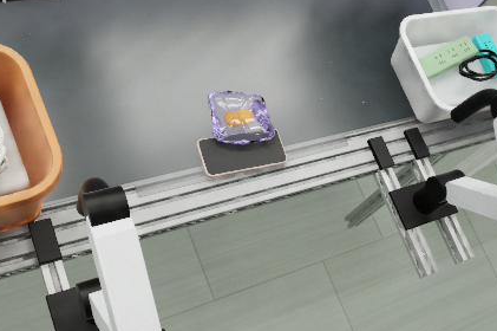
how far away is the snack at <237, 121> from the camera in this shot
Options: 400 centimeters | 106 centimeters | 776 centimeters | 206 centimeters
106 centimeters
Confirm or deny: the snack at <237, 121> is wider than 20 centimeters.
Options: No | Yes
No
